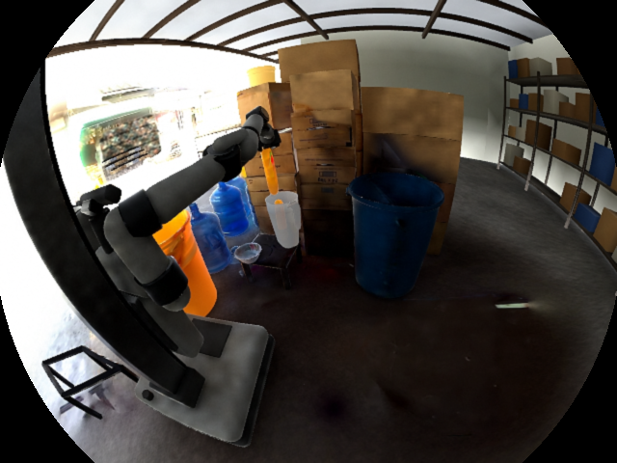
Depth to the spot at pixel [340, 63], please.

115.0 cm

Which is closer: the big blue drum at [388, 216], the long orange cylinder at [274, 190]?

the big blue drum

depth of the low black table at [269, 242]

126.1 cm

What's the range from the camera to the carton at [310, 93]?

88.5 cm

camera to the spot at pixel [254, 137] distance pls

49.0 cm

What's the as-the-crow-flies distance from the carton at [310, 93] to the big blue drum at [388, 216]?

67.3 cm

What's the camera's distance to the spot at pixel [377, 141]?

103.9 cm

